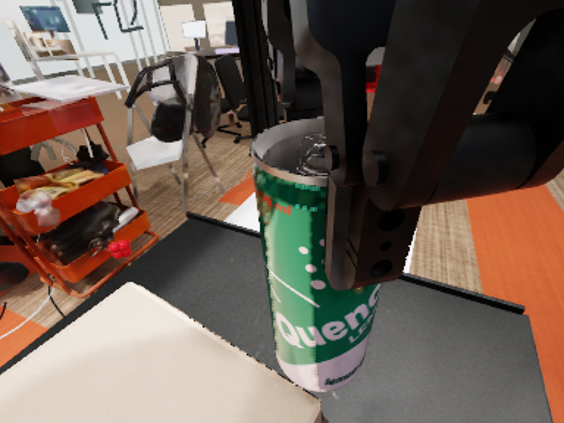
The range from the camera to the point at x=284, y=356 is 13.7 cm.
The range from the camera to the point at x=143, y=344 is 19.8 cm.
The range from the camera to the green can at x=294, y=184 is 7.5 cm.
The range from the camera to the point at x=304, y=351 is 12.1 cm.
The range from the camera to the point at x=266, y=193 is 8.3 cm.
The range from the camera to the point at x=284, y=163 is 8.7 cm.
